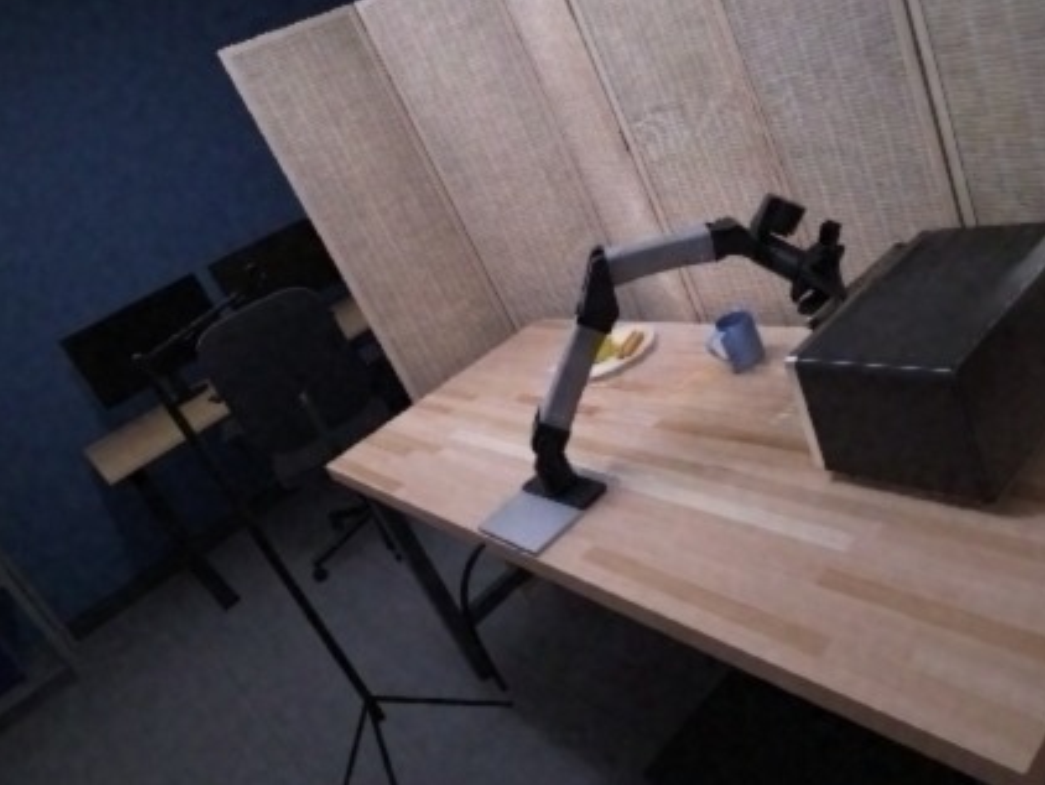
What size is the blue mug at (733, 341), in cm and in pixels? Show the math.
Physical size ≈ 11.9 cm
Edge pixels: (723, 317), (744, 368)
Size in the image = √((744 − 723)² + (368 − 317)²) = 55 px
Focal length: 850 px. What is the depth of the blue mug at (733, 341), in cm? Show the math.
Depth = focal length × physical size ÷ size in the image = 850 × 11.9 ÷ 55 = 183.9 cm
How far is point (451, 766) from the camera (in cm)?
216.7
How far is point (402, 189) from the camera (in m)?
2.366
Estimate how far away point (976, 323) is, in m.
1.084
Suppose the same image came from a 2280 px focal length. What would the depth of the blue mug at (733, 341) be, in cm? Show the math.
Depth = focal length × physical size ÷ size in the image = 2280 × 11.9 ÷ 55 = 493.3 cm
